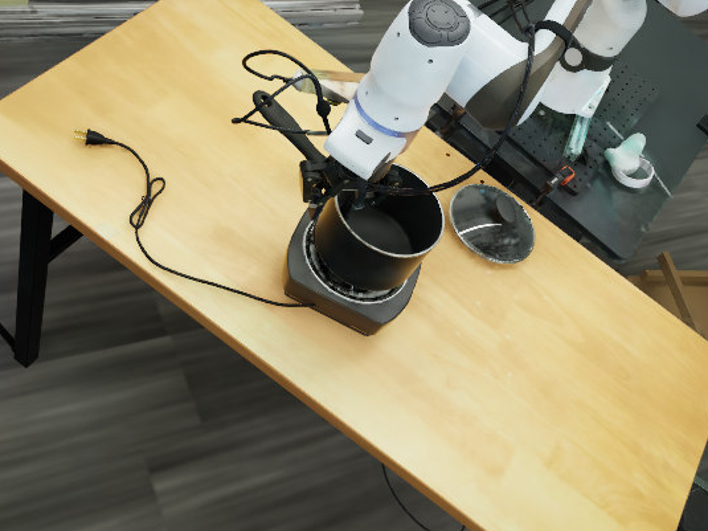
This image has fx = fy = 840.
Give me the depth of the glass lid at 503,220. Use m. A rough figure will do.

1.4 m.

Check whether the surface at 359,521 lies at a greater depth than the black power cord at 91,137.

Yes.

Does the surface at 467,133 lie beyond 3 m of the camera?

No.

